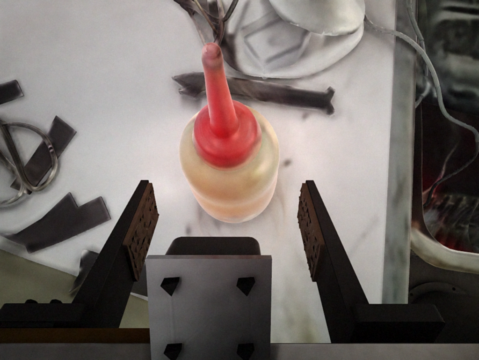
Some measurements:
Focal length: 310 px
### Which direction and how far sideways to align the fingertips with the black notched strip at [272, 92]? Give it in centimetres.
right: 3.5 cm

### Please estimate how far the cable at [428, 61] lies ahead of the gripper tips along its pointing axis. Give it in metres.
0.162 m

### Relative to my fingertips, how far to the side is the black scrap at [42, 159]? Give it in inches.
left: 6.3 in

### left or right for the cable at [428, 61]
right

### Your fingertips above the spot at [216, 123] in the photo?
no

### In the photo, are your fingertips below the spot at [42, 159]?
yes

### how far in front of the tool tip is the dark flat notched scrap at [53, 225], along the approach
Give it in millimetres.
48 mm

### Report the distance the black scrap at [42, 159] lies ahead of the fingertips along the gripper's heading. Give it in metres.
0.090 m

